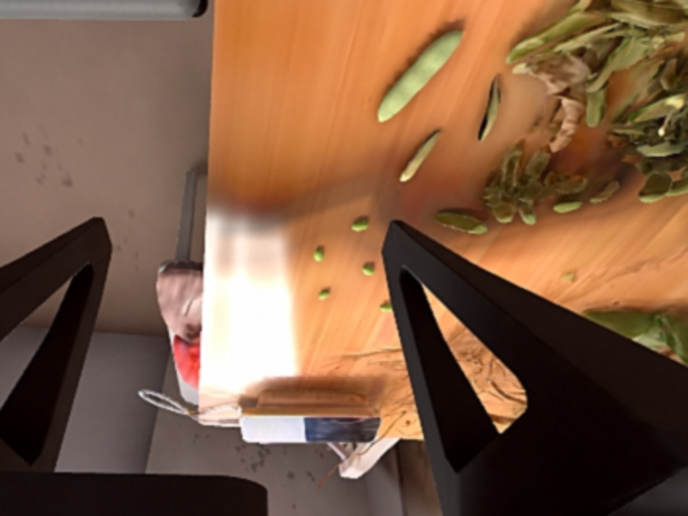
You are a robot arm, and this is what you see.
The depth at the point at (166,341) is 154.5 cm.
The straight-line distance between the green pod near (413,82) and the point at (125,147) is 99.5 cm.
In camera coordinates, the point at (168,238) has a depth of 115.9 cm.
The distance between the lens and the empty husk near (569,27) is 18.6 cm.
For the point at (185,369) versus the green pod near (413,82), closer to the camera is the green pod near (413,82).
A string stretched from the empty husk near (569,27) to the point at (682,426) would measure 18.9 cm.
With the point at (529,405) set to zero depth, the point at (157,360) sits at 140.2 cm.
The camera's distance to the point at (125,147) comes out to 88.9 cm.
